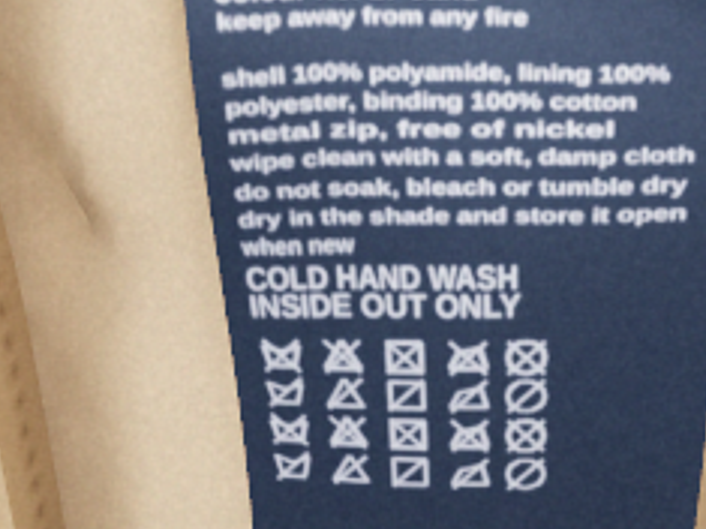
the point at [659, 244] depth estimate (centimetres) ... 7.5
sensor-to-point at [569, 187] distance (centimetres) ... 7.4
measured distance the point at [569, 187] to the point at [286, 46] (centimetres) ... 2.1
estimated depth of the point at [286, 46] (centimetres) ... 7.4
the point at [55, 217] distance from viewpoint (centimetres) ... 8.7
